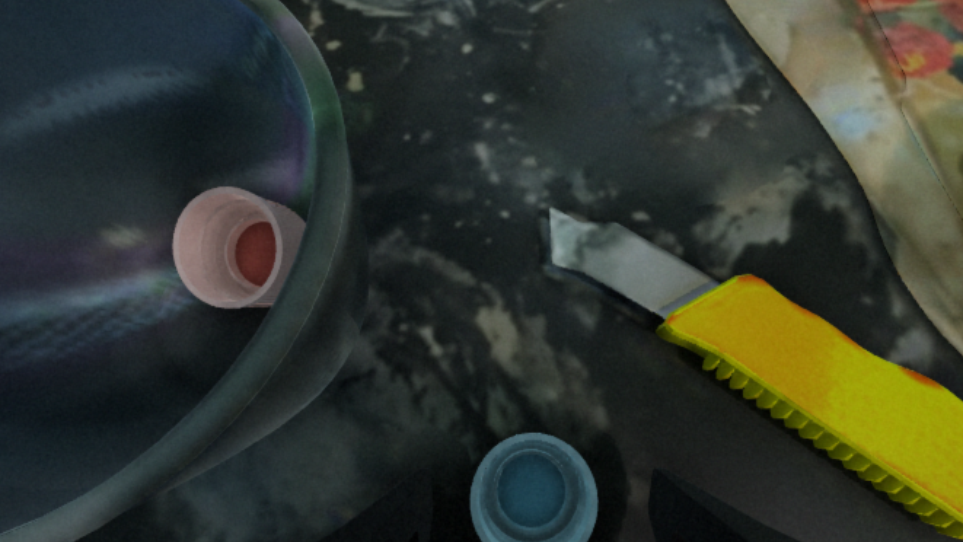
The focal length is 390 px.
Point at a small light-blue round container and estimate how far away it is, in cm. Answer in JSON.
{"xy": [549, 522], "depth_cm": 10.5}
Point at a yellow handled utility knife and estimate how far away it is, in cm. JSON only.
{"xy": [893, 427], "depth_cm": 10.3}
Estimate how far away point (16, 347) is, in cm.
9.2
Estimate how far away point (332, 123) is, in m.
0.061
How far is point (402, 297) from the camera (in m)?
0.124
